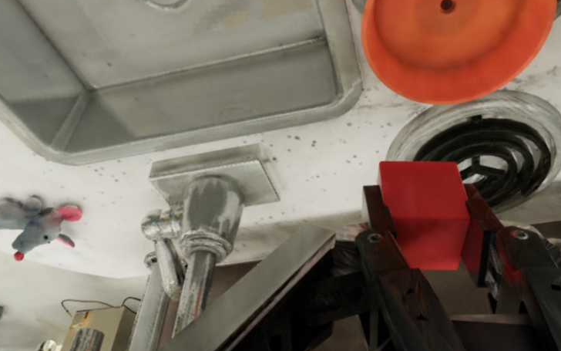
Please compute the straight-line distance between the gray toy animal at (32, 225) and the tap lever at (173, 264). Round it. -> around 13 cm
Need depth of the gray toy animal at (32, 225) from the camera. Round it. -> around 39 cm
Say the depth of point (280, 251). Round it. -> around 11 cm
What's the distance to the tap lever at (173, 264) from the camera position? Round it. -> around 35 cm
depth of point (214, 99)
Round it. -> around 34 cm
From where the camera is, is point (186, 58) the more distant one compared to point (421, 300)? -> yes
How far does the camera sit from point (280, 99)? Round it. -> around 32 cm
